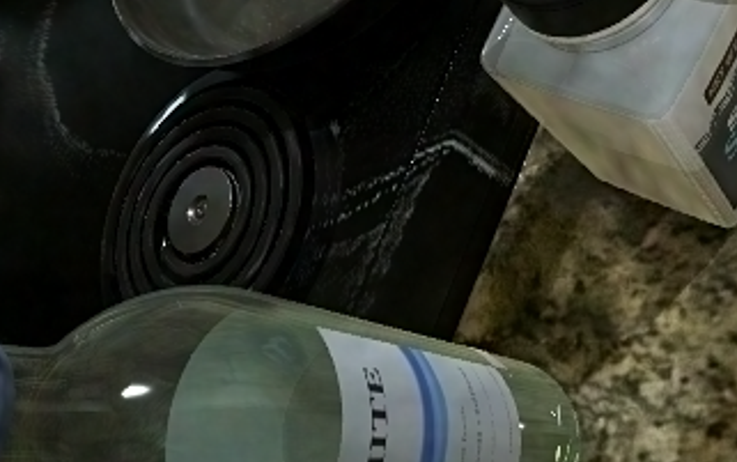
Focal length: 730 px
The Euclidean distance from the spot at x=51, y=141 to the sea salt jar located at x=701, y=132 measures 0.466 meters.
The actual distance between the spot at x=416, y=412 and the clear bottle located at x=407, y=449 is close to 0.011 meters.
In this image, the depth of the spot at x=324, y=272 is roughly 0.367 meters.
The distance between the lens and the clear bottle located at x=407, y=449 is 0.206 meters.
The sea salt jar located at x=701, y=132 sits 0.228 meters from the camera.
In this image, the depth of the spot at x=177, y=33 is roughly 0.452 meters.
